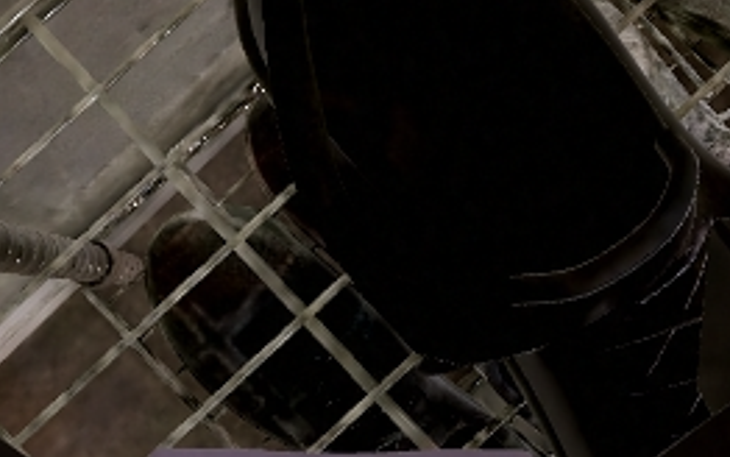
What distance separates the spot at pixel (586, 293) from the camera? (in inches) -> The spot at pixel (586, 293) sits about 12.9 in away.
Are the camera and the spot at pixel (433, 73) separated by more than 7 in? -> yep
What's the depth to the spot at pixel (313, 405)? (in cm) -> 78.9 cm, roughly.
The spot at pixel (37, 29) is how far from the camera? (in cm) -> I'd estimate 44.3 cm.
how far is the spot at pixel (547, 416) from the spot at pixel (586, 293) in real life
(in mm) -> I get 90 mm.
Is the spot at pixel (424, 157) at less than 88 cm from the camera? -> yep
